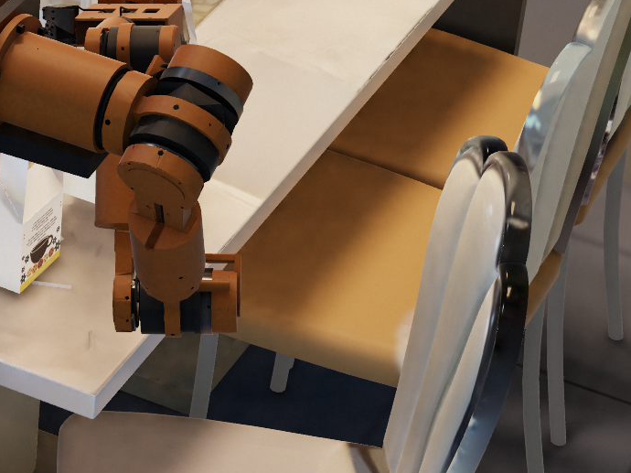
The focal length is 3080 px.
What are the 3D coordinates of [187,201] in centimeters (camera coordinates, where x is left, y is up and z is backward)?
(13.8, 3.7, -331.3)

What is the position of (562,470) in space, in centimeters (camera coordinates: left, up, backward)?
(-38.8, -36.7, -482.8)

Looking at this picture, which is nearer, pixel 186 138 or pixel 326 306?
pixel 186 138

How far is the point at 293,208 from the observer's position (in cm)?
452.6

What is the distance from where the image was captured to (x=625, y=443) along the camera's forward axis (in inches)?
192.98

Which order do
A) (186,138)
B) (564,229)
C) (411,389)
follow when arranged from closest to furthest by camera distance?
(186,138)
(411,389)
(564,229)

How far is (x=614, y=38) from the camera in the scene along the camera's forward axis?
4285mm

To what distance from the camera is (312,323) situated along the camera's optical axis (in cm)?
431.2

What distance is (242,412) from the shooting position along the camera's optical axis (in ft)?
15.96

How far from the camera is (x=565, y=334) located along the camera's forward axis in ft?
16.81

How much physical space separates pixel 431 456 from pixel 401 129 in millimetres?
1072

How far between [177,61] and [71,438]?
86.9cm

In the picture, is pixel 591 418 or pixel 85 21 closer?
pixel 85 21

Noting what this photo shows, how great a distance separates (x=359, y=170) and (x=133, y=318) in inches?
43.38

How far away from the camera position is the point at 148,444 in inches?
159.55

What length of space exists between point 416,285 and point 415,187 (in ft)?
0.84

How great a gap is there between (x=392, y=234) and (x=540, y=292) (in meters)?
0.23

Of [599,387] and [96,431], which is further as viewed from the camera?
[599,387]

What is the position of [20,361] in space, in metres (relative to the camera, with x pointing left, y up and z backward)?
(0.360, -0.153, -3.756)

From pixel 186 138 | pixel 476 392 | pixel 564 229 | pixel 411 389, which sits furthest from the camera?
pixel 564 229

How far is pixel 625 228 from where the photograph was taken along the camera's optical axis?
212.53 inches

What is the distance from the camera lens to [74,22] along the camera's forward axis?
3.81 m

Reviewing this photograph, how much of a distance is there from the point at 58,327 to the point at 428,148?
104.0cm
